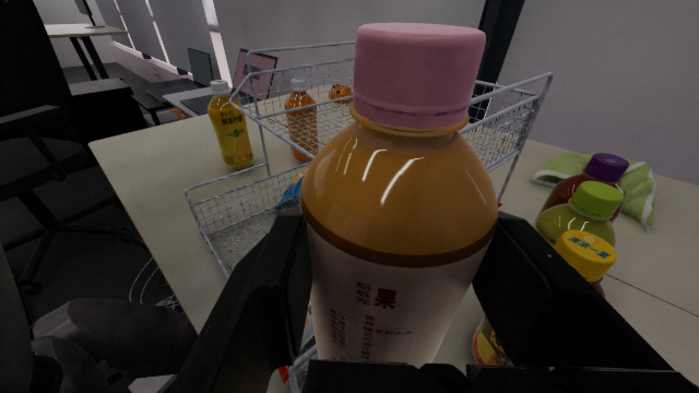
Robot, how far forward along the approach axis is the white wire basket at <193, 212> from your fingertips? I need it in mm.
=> 209 mm
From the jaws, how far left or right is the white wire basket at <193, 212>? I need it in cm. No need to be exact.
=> 23 cm to the left
